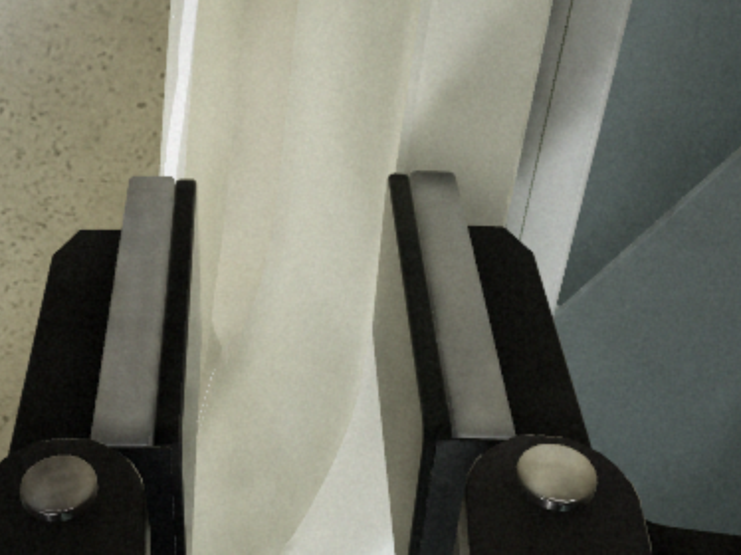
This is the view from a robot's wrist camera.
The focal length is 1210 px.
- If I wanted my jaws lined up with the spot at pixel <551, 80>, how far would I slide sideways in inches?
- 1 in right
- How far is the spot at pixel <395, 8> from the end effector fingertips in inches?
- 1 in
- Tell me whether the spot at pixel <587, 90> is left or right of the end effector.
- Right
